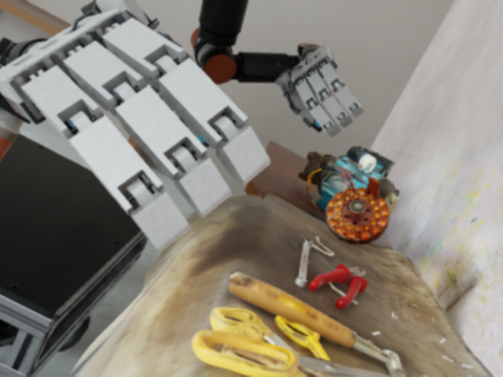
**Question:** With the gripper opened to 6 cm, will the copper wound motor stator near (x=340, y=214) fit between the fingers?
A. Yes B. No
**Answer:** B

**Question:** Please compare the copper wound motor stator near (x=340, y=214) and the hammer near (x=244, y=287) and say which is nearer to the camera.
A. the hammer B. the copper wound motor stator
**Answer:** A

**Question:** Please give distance of the silver wrench near (x=302, y=281) from the copper wound motor stator near (x=340, y=214).
A. 66 cm B. 39 cm C. 112 cm
**Answer:** B

